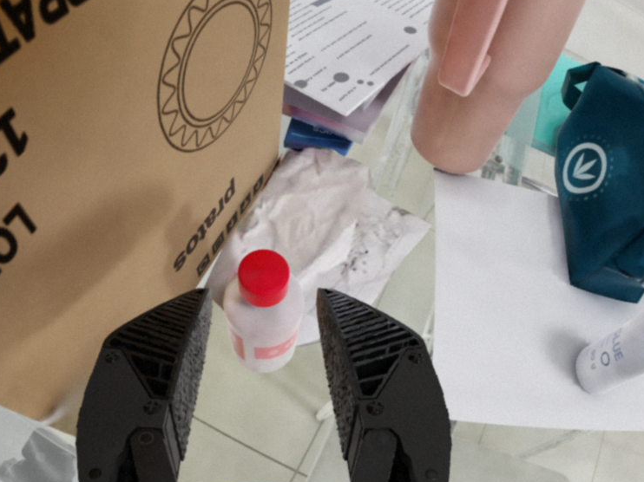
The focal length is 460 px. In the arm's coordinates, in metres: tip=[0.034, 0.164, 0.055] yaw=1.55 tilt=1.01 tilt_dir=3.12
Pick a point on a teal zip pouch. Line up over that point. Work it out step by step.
Teal zip pouch: pixel (602, 180)
Spot straight below the gripper: (263, 330)
Offset right in the picture ≈ 0.276 m
Offset up in the picture ≈ 0.121 m
Picture right, in the arm's axes = (cos(yaw), sin(yaw)) = (cos(1.55), sin(1.55)) = (0.021, 1.000)
Picture up, in the arm's axes = (-sin(yaw), cos(yaw)) = (-1.000, 0.021)
Move = offset right × picture right + offset up × picture up = 0.276 × (0.021, 1.000) + 0.121 × (-1.000, 0.021) = (-0.115, 0.279) m
New position = tip + move = (0.034, 0.164) + (-0.115, 0.279) = (-0.081, 0.443) m
Distance to move = √((-0.115)² + 0.279²) = 0.302 m
Lined up to begin with (within 0.02 m)? 0.302 ≥ 0.02, so no
